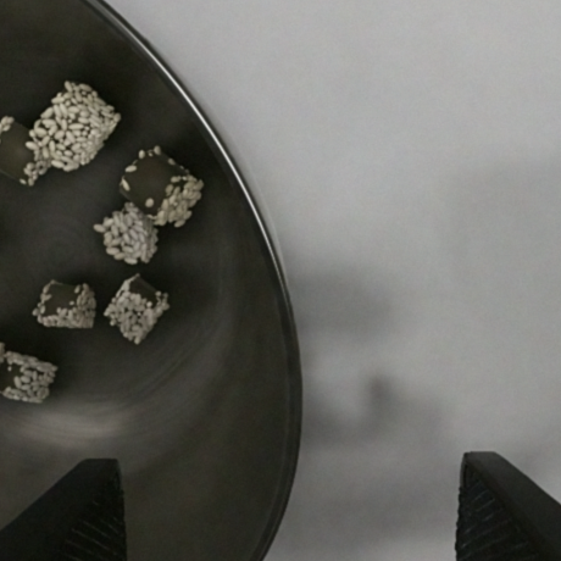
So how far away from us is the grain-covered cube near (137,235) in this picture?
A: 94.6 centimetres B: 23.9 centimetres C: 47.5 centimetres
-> B
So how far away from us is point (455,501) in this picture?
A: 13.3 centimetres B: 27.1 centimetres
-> B
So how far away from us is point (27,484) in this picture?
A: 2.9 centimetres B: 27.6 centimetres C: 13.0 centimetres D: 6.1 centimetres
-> B
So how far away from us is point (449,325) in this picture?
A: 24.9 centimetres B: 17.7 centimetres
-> A
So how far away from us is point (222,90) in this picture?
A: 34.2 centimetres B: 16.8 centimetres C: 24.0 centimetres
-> C
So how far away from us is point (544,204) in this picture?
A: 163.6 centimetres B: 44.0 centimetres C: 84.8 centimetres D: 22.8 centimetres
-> D
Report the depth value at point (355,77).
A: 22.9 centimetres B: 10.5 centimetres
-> A
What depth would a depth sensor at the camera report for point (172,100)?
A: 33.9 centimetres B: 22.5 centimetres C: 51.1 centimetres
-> B
